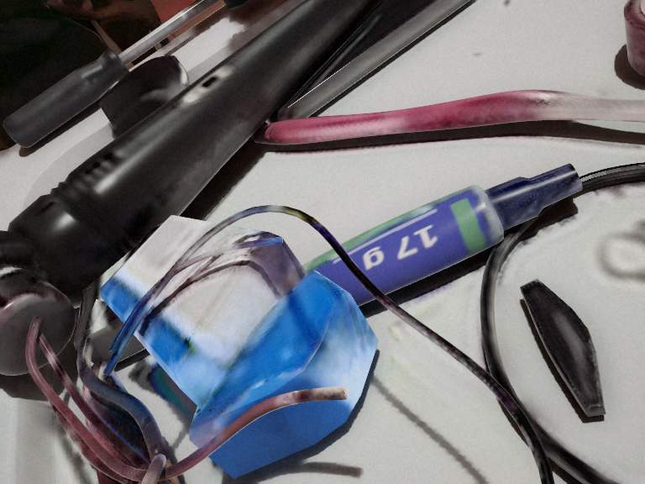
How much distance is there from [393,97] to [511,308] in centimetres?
11.2

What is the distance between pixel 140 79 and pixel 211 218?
0.353 feet

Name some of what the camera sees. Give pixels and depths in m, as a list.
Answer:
- black handled screwdriver (40, 113): 0.298 m
- pink toothbrush (595, 107): 0.151 m

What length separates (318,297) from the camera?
123mm

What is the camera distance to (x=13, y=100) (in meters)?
1.357

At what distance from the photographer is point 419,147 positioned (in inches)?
7.42

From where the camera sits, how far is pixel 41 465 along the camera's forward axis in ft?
0.513

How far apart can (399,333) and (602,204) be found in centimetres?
5.9

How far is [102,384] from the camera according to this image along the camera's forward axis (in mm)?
153

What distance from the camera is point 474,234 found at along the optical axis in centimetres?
13.6

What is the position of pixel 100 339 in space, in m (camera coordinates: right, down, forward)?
(-0.065, 0.028, 0.166)

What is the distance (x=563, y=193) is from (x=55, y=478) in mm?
153

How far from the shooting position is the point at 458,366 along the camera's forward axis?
127 mm

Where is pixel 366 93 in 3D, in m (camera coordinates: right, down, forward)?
(0.018, -0.060, 0.228)

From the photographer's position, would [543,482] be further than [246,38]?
No

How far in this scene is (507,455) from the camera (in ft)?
0.359

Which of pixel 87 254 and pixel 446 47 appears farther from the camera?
pixel 446 47

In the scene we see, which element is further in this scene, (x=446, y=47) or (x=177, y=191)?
(x=446, y=47)
